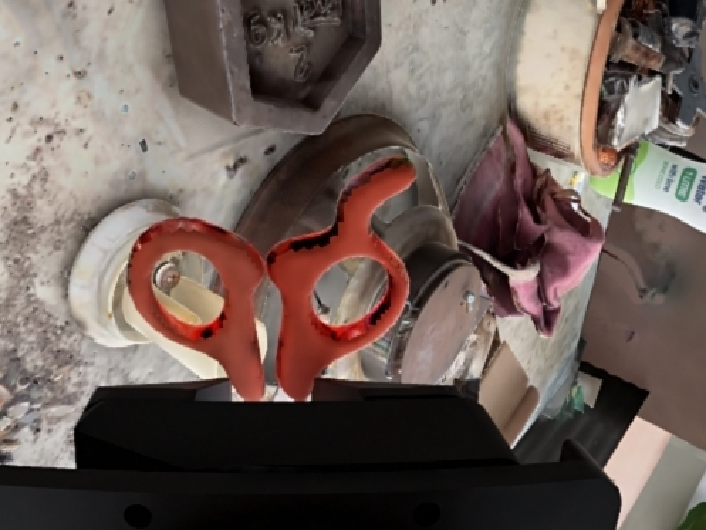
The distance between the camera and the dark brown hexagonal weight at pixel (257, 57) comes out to 29.4 centimetres.
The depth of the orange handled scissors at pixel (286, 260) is 16.5 centimetres.
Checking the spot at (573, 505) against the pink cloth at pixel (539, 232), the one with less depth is the spot at (573, 505).
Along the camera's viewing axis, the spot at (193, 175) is 33.4 centimetres out.
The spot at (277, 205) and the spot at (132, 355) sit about 10.8 centimetres from each other.
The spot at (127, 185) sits 30.3 centimetres from the camera.
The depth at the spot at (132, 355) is 34.6 centimetres.
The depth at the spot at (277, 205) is 37.5 centimetres.
